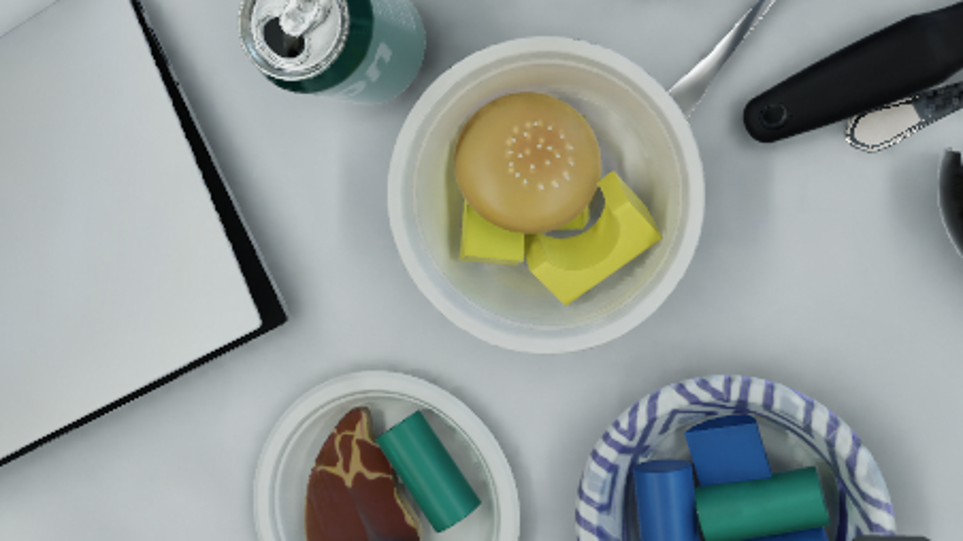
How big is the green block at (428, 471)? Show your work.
Actual span ≈ 6.0 cm
Opposite edges: (396, 423), (460, 519)
Apparent span = √((460 − 396)² + (519 − 423)²) = 115 px
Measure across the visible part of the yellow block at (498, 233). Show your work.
Actual span ≈ 3.1 cm
Opposite edges: (462, 230), (523, 236)
Apparent span = √((523 − 462)² + (236 − 230)²) = 61 px
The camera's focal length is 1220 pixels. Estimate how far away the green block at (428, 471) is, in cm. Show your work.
Depth = focal length × actual span ÷ apparent span = 1220 × 6.0 ÷ 115 = 63.7 cm
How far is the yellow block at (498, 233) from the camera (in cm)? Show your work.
Depth = focal length × actual span ÷ apparent span = 1220 × 3.1 ÷ 61 = 62.0 cm
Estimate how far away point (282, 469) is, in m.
0.69
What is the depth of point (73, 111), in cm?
69.3
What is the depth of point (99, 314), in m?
0.68
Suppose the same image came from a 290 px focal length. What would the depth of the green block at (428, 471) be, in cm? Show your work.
Depth = focal length × actual span ÷ apparent span = 290 × 6.0 ÷ 115 = 15.1 cm
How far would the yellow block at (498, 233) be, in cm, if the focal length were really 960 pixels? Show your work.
Depth = focal length × actual span ÷ apparent span = 960 × 3.1 ÷ 61 = 48.8 cm
